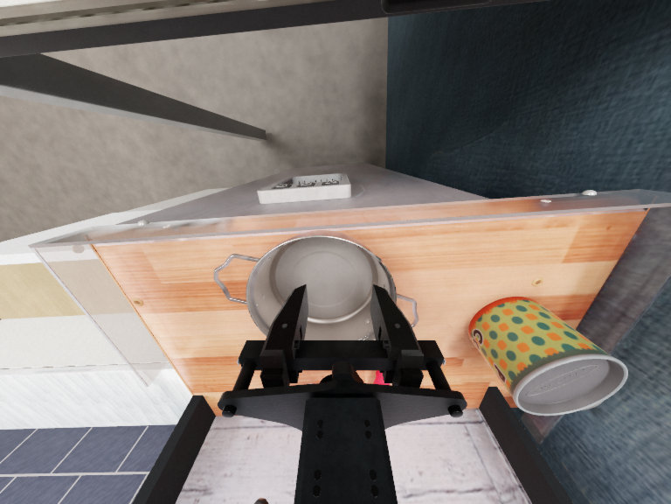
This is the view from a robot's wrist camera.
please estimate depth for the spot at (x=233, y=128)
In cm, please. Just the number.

60.8

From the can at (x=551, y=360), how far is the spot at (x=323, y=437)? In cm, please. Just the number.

15.8

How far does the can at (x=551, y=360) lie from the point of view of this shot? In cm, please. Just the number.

12.8

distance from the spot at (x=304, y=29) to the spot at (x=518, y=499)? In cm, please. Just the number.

124.0

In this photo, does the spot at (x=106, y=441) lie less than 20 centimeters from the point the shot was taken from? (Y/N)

N

